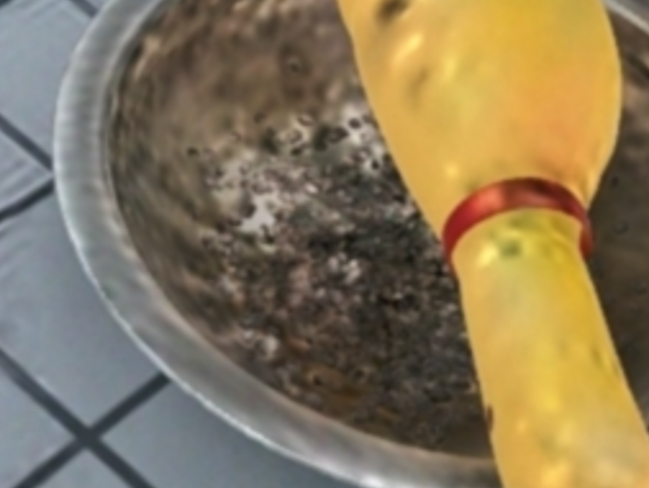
| additional distance the point at (3,142) beyond the point at (437,484) | 8.1 cm |
| the yellow rubber chicken at (475,62) distance to camera | 19.1 cm |
| the round metallic bowl at (206,88) camera range | 24.6 cm |
